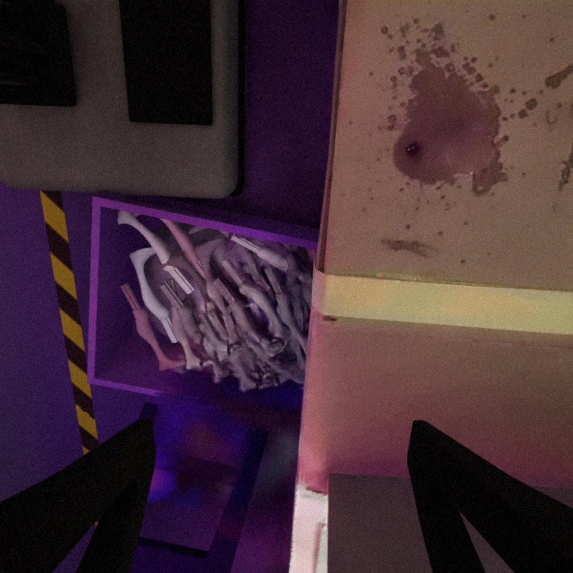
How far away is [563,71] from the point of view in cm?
18.9

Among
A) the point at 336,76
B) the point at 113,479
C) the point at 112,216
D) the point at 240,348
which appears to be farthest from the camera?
the point at 240,348

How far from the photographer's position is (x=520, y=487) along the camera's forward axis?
0.074 metres

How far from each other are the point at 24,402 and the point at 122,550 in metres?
1.403

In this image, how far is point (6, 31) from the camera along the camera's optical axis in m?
0.589

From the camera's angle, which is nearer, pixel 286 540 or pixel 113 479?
pixel 113 479

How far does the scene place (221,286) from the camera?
0.941 metres

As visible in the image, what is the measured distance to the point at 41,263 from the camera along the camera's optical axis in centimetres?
108.9

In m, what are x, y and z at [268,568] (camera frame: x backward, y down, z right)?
(-1.471, 0.977, -0.061)

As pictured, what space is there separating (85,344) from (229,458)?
1.776 feet

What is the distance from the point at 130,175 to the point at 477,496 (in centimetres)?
83.4

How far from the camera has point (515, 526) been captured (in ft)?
0.215

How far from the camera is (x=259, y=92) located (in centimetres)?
92.5

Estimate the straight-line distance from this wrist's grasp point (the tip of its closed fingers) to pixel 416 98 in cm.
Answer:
16.5

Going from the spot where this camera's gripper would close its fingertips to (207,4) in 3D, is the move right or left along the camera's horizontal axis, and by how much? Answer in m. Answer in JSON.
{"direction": "left", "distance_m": 0.127}

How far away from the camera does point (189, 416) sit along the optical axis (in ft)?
4.093

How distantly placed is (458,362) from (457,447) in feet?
0.588

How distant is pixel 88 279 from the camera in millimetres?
1100

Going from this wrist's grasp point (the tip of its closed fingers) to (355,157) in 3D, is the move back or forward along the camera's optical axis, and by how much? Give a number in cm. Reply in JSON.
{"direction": "forward", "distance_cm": 9.6}

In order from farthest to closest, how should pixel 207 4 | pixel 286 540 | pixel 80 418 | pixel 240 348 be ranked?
pixel 286 540 > pixel 80 418 > pixel 240 348 > pixel 207 4

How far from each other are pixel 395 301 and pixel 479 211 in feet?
0.205

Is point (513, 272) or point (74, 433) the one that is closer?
point (513, 272)

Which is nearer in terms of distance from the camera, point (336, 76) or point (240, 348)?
point (336, 76)

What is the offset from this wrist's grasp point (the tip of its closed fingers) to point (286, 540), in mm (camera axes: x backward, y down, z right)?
(-1306, 807, 0)

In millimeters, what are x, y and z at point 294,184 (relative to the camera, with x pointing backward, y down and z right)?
(-994, -238, 19)

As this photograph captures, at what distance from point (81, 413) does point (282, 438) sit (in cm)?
59.9

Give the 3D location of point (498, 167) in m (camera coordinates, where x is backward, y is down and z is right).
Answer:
(-0.205, -0.057, 0.103)
